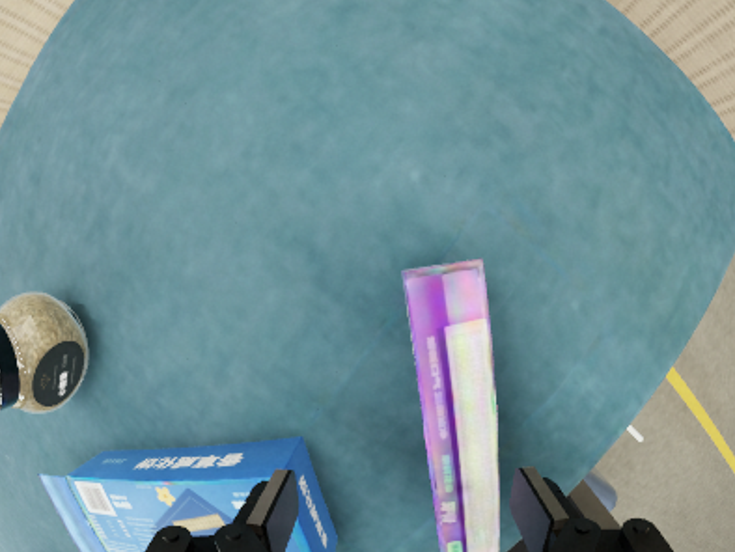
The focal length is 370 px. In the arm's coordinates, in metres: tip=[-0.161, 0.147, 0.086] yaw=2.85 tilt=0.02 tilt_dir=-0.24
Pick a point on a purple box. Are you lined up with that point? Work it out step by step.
Purple box: at (461, 370)
Where the gripper would land: (403, 397)
Error right in the picture ≈ 0.028 m
Error up in the picture ≈ 0.035 m
Picture right, in the arm's axes = (cos(yaw), sin(yaw)) = (cos(2.85), sin(2.85)) = (-0.958, 0.287)
Picture up, in the arm's axes = (-sin(yaw), cos(yaw)) = (-0.287, -0.958)
Move = error right × picture right + error up × picture up = 0.028 × (-0.958, 0.287) + 0.035 × (-0.287, -0.958) = (-0.037, -0.025) m
Target = tip + move = (-0.161, 0.147) + (-0.037, -0.025) = (-0.198, 0.122) m
Distance to move = √((-0.037)² + (-0.025)²) = 0.045 m
Lined up (within 0.02 m)? 0.045 ≥ 0.02, so no
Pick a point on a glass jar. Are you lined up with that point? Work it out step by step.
Glass jar: at (53, 345)
Where the gripper would land: (403, 397)
Error right in the picture ≈ -0.253 m
Error up in the picture ≈ 0.038 m
Picture right, in the arm's axes = (cos(yaw), sin(yaw)) = (cos(2.85), sin(2.85)) = (-0.958, 0.287)
Picture up, in the arm's axes = (-sin(yaw), cos(yaw)) = (-0.287, -0.958)
Move = error right × picture right + error up × picture up = -0.253 × (-0.958, 0.287) + 0.038 × (-0.287, -0.958) = (0.231, -0.109) m
Target = tip + move = (-0.161, 0.147) + (0.231, -0.109) = (0.070, 0.038) m
Distance to move = √(0.231² + (-0.109)²) = 0.255 m
Lined up (within 0.02 m)? 0.255 ≥ 0.02, so no
